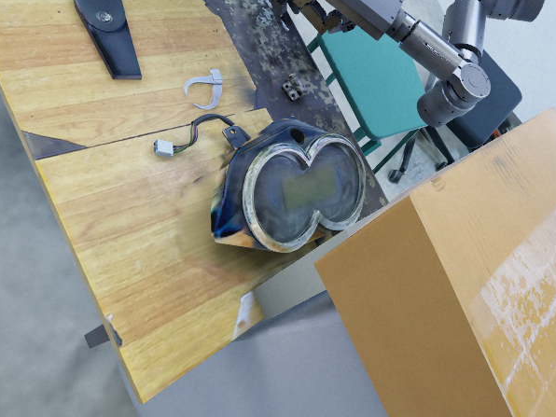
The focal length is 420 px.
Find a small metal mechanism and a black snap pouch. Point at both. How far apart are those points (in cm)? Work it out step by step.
Small metal mechanism: pixel (295, 90), depth ~ 65.6 cm
Black snap pouch: pixel (107, 41), depth ~ 51.3 cm
Difference in the image plane ~ 23.2 cm
Depth difference = 65.6 - 51.3 = 14.3 cm
Total distance = sqrt(difference in the image plane**2 + depth difference**2) = sqrt(23.2**2 + 14.3**2) = 27.3 cm
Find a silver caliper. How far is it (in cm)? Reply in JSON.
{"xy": [215, 82], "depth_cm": 58.7}
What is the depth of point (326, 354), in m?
0.402
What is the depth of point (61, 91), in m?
0.470
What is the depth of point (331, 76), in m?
1.649
